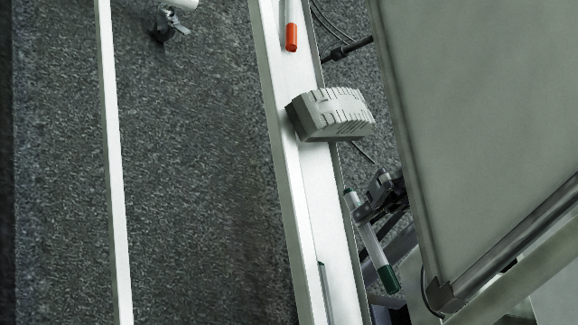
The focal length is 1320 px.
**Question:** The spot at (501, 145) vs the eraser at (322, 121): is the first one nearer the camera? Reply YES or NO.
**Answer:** YES

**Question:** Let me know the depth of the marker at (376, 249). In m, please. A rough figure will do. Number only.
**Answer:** 1.6

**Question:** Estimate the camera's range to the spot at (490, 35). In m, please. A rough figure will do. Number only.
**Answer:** 1.4

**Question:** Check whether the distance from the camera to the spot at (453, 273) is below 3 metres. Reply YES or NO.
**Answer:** YES

